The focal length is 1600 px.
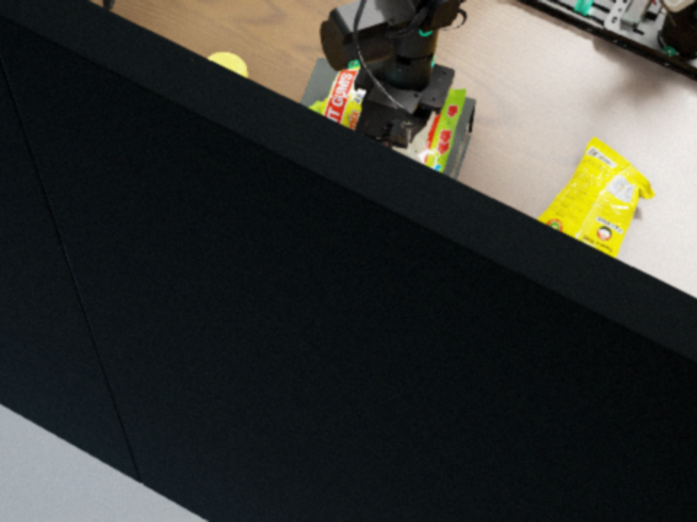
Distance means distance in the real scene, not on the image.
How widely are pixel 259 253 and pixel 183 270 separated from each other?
92 mm

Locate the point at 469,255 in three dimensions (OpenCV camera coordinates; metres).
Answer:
(0.054, -0.002, 0.718)

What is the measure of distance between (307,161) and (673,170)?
1.322 m

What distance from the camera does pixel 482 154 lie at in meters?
1.994

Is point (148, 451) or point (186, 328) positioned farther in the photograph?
point (148, 451)

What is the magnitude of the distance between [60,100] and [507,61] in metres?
1.304

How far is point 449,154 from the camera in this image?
1.896m

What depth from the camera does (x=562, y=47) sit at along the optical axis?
2069 mm

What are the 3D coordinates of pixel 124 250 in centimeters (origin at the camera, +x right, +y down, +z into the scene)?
(-13.2, -0.6, 94.2)

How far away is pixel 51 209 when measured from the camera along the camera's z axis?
37.58 inches

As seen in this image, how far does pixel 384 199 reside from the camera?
0.725 metres

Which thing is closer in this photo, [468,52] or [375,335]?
[375,335]

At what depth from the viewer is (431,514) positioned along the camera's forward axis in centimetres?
104.1

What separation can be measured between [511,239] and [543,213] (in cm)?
123.6

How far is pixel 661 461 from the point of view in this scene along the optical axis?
2.589 ft

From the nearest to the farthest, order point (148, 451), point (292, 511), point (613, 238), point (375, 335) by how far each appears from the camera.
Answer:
1. point (375, 335)
2. point (292, 511)
3. point (148, 451)
4. point (613, 238)

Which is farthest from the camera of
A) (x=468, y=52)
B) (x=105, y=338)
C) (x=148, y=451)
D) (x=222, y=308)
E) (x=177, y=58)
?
(x=468, y=52)

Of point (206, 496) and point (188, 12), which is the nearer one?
point (206, 496)

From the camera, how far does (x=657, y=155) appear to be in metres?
1.994

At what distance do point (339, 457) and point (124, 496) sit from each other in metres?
0.396

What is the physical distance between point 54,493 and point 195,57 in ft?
2.356

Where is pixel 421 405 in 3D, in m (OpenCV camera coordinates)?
(0.041, 0.081, 0.895)

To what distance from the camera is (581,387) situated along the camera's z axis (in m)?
0.768
